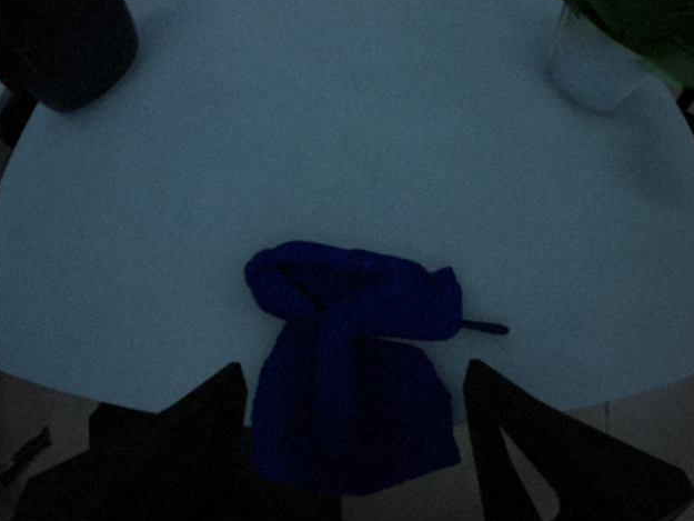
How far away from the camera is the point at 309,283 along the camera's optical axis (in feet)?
0.593

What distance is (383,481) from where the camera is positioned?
152 millimetres

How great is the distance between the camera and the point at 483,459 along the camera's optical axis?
0.085 meters

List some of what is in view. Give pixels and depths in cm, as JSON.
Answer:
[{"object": "blue cloth", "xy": [332, 407], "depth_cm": 14.0}]

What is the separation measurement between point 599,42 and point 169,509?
976 mm

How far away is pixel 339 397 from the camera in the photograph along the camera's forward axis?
0.466ft

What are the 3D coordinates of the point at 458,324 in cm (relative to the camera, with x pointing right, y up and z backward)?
(5.2, -3.0, -15.7)

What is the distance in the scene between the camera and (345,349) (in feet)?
0.494

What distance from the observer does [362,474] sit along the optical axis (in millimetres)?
150

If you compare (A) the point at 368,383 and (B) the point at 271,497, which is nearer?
(A) the point at 368,383

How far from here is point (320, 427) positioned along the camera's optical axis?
0.451 feet

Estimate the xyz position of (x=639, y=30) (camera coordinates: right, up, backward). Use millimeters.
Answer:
(199, 156, -141)

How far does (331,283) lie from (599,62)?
265 mm

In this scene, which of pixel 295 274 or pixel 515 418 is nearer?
pixel 515 418

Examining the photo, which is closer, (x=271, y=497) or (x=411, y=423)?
(x=411, y=423)

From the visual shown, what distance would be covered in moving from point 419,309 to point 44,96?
1.267ft

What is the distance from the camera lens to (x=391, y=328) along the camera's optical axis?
0.155 metres

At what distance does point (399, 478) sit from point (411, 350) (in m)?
0.069
